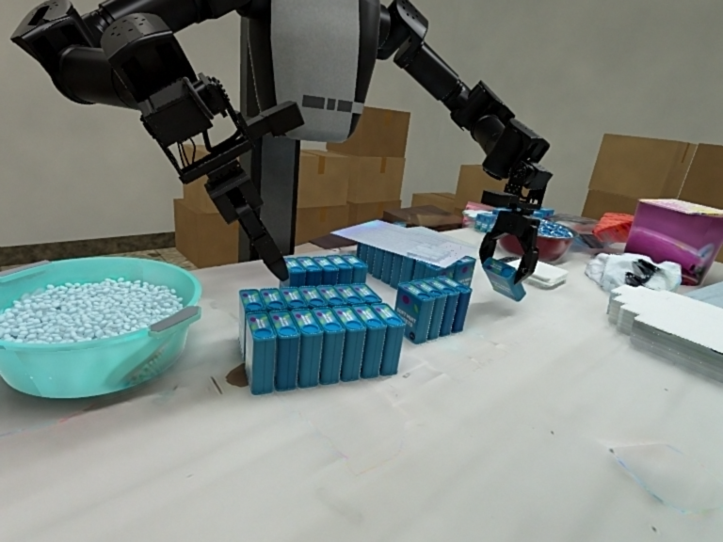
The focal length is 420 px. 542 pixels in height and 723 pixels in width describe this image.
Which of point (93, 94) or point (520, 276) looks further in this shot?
point (520, 276)

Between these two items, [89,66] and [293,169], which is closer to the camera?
[89,66]

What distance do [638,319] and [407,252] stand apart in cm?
53.8

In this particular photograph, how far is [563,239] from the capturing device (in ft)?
4.70

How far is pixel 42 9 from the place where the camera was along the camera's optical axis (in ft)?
2.07

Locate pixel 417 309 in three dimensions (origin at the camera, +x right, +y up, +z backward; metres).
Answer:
(0.110, -0.075, -0.818)

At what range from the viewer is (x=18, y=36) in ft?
1.83

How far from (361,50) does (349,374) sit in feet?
2.31

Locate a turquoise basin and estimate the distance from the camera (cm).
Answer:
(69, 372), 55.1 cm

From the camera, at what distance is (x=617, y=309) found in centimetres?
102.5

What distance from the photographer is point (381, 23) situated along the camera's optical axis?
1000mm

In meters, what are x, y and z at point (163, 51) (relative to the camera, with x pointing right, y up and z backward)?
(-0.227, 0.252, -0.479)

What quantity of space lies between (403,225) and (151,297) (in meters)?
0.79

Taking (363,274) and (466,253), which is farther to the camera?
(466,253)

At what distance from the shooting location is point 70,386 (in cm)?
56.6

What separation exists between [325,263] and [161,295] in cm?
33.9

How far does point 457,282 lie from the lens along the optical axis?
3.001 ft

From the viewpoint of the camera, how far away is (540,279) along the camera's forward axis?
1235mm
